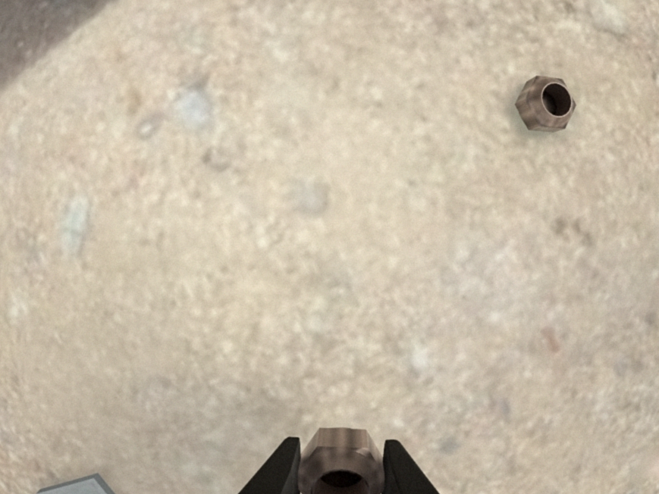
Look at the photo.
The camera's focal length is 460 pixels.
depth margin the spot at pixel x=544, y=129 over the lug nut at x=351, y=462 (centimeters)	6
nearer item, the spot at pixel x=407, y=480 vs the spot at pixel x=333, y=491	spot at pixel x=407, y=480
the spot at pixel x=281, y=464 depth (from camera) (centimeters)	8
